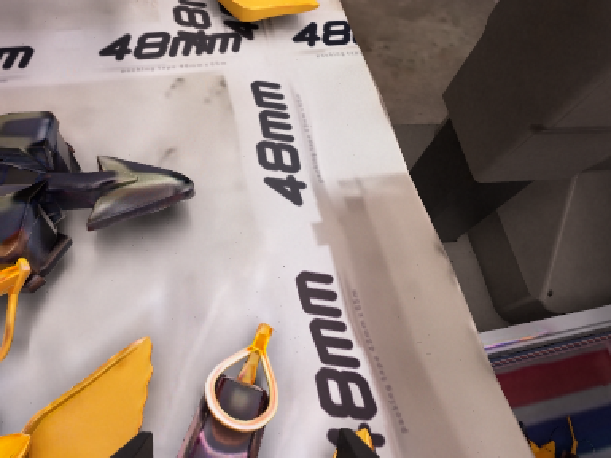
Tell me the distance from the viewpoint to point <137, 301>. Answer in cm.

20.6 centimeters or so.

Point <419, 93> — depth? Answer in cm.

That's 136.1 centimeters.

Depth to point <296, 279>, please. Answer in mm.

That's 228 millimeters.

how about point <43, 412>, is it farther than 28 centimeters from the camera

No.

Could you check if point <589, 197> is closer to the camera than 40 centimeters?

No.

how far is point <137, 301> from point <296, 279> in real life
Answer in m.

~0.090 meters

